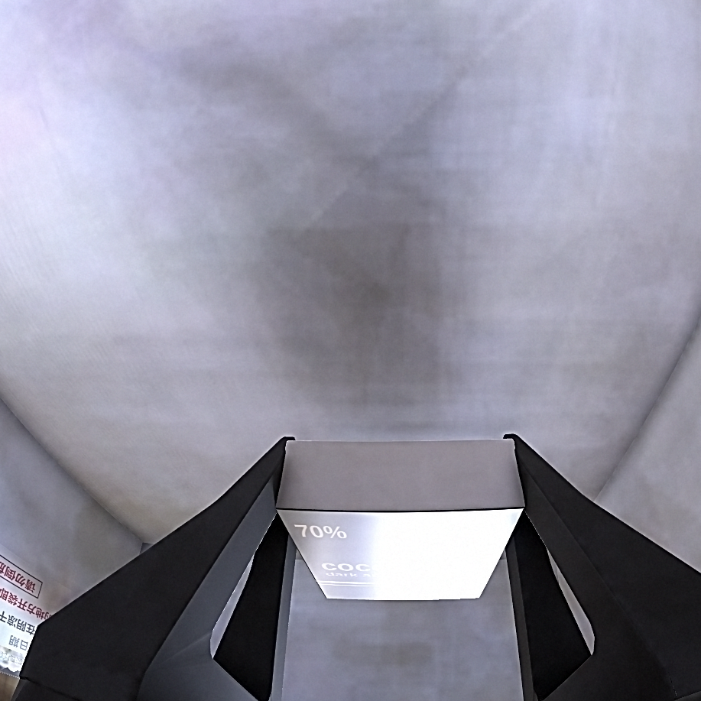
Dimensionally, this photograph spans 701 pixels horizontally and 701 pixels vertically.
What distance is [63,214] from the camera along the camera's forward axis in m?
0.10

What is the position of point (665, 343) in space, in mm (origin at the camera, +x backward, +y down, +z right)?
(-115, -3, 96)

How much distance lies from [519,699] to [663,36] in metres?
0.28

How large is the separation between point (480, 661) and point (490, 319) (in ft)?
0.66

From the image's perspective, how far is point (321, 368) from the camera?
13.6 cm

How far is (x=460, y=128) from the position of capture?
0.08 metres

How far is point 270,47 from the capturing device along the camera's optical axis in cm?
7.4

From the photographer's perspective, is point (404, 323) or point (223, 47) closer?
point (223, 47)

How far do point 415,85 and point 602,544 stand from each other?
0.287 ft

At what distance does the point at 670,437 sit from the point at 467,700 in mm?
178

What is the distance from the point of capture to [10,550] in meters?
0.16

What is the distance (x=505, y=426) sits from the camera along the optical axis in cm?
14.9

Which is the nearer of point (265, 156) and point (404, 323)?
point (265, 156)

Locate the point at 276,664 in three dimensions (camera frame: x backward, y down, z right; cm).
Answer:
(-8.1, 6.8, -1.8)

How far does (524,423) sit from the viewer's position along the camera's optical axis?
5.80 inches

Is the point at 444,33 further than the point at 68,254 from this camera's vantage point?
No

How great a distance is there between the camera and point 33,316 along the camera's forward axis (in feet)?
0.43
